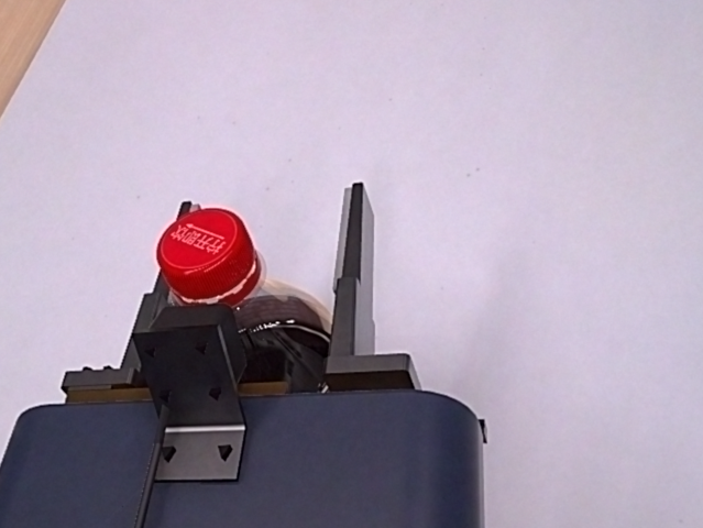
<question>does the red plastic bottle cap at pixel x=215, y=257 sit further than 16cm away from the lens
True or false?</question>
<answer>true</answer>
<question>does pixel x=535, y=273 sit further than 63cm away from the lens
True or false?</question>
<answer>false</answer>
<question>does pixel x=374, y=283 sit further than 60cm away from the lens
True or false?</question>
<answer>false</answer>
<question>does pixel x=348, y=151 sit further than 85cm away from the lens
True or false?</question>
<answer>false</answer>
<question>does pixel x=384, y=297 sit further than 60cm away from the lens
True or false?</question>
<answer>false</answer>
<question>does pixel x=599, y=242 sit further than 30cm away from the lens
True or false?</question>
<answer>true</answer>
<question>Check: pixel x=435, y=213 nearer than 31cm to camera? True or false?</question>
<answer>false</answer>
